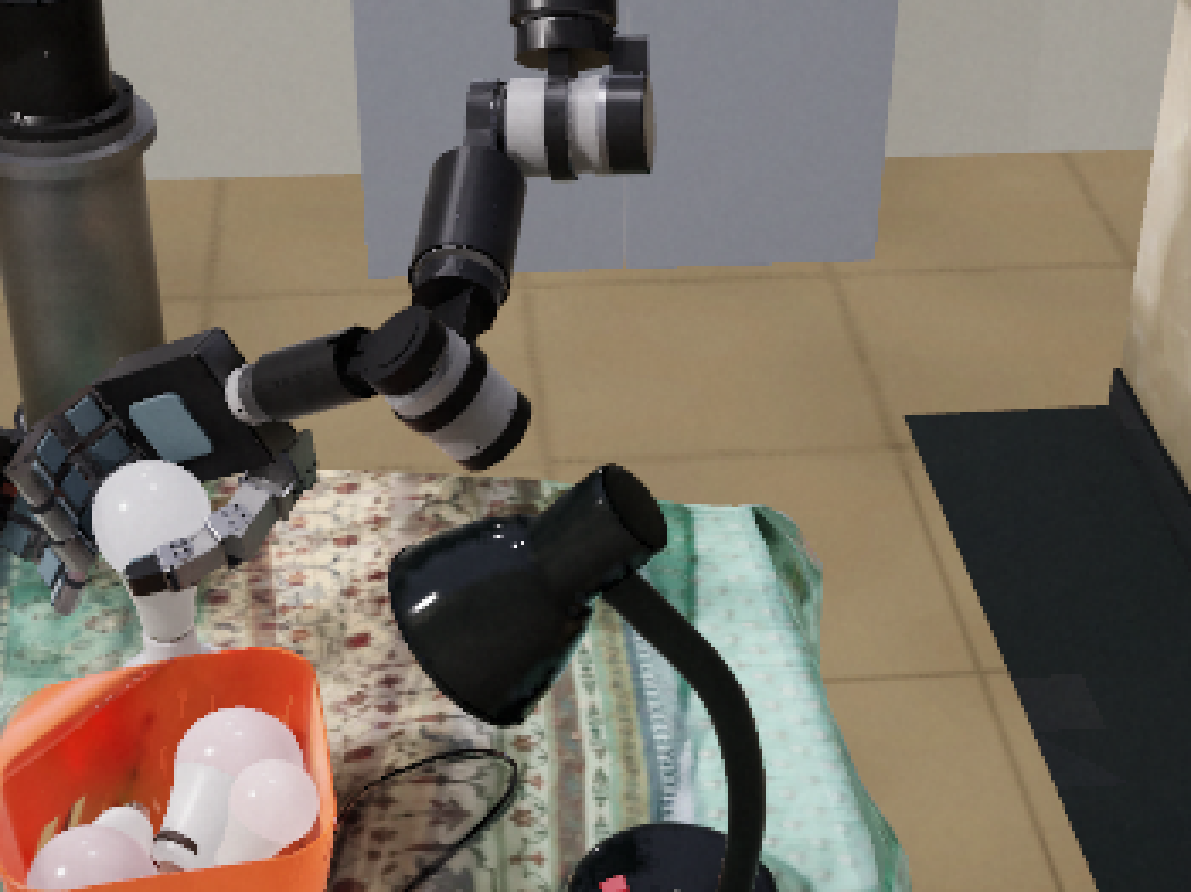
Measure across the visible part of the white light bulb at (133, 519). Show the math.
Actual size ~ 8.3 cm
Edges: (98, 548), (190, 474)
Apparent size = sqrt((190 - 98)**2 + (548 - 474)**2) = 118 px
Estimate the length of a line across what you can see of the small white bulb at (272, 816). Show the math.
Actual size ~ 5.7 cm
Edges: (228, 806), (312, 825)
Apparent size = sqrt((312 - 228)**2 + (825 - 806)**2) = 86 px
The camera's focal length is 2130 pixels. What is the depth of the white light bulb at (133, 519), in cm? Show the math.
Distance from the camera = focal length * actual size / apparent size = 2130 * 8.3 / 118 = 149.8 cm
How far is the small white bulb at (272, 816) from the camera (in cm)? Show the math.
Distance from the camera = focal length * actual size / apparent size = 2130 * 5.7 / 86 = 141.2 cm
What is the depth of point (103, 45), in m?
1.79
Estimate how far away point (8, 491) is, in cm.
173.1
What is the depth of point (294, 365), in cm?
144.4
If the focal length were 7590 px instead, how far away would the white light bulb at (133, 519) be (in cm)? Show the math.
Distance from the camera = focal length * actual size / apparent size = 7590 * 8.3 / 118 = 533.9 cm
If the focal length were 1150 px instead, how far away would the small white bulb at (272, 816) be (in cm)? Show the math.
Distance from the camera = focal length * actual size / apparent size = 1150 * 5.7 / 86 = 76.2 cm
